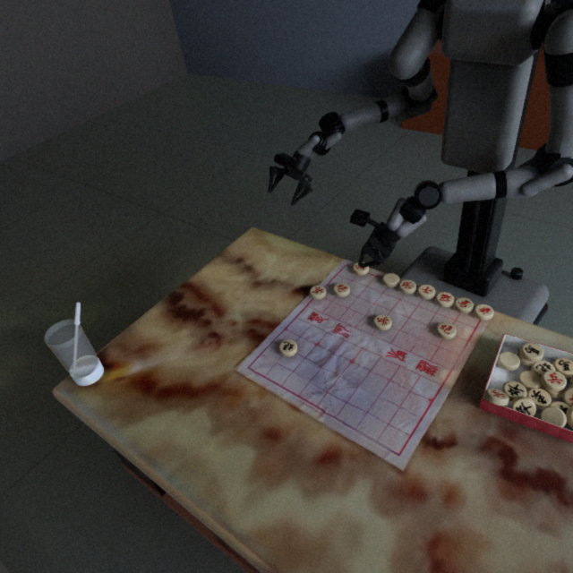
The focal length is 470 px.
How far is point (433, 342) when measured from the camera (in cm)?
112.8

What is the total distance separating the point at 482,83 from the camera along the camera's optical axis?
3.566 feet

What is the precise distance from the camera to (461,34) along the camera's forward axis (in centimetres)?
102.7

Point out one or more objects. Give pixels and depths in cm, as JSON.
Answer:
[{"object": "clear cup", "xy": [86, 359], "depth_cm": 112.0}, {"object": "chess board sheet", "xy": [336, 343], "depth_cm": 116.4}, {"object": "xiangqi disc", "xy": [531, 380], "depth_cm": 99.8}]

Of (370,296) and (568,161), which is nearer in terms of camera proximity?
(568,161)

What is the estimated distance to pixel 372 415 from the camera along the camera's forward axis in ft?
3.283

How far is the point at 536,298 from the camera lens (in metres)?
1.572

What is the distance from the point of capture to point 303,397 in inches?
41.59

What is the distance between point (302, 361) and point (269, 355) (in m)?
0.084

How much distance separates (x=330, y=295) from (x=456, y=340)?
349 mm

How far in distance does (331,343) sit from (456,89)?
0.690 meters

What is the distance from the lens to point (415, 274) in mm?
1731

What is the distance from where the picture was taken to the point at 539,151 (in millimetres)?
1047

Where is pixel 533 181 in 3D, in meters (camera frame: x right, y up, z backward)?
(0.547, 0.233, -1.034)

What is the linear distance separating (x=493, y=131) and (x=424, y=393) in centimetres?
65.3

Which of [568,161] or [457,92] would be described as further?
[457,92]

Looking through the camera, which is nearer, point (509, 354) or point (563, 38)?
point (563, 38)

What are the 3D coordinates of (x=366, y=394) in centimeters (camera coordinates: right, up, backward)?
(17.9, -24.1, -104.3)
